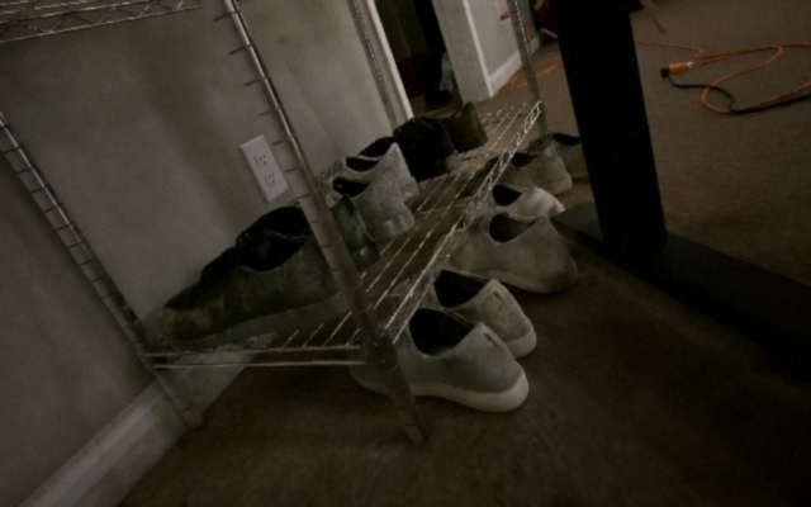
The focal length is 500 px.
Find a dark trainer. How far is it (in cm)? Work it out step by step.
Location: (289, 294)
Endpoints: (237, 243), (258, 335)
Apparent size = √((258 - 237)² + (335 - 243)²) = 94 px
Physical size ≈ 11.6 cm
Depth = focal length · physical size / apparent size = 500 · 11.6 / 94 = 61.7 cm
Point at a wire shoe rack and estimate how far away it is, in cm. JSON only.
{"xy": [394, 379], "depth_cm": 52.3}
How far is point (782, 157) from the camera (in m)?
0.85
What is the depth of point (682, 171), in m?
0.94
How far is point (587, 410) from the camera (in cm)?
52.0
